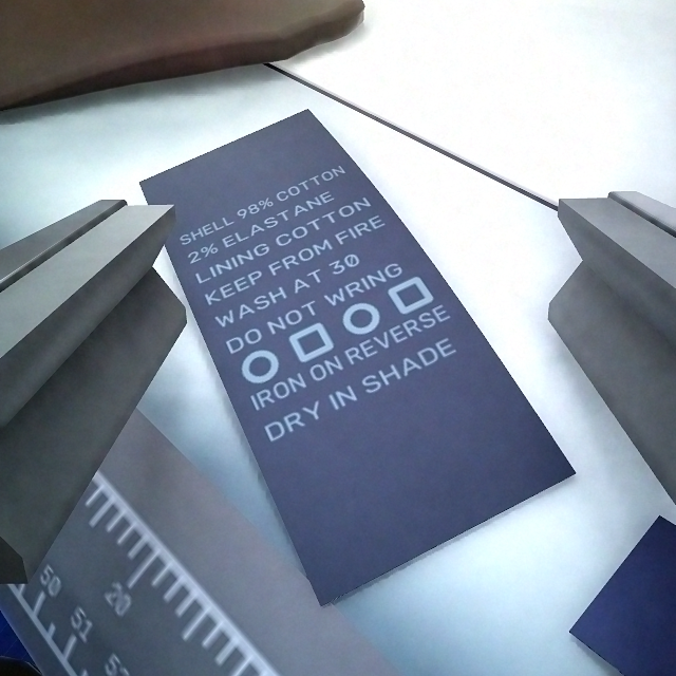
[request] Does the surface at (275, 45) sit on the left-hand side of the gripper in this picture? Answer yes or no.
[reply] yes
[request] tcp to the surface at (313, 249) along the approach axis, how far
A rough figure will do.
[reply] 0.01m
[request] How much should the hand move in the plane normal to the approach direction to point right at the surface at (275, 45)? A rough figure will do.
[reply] left 0.02m and up 0.03m
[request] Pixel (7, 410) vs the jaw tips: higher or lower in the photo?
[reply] lower
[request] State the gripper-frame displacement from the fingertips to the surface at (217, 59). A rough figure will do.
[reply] left 0.03m, up 0.03m and forward 0.06m
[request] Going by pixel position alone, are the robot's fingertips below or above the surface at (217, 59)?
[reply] below
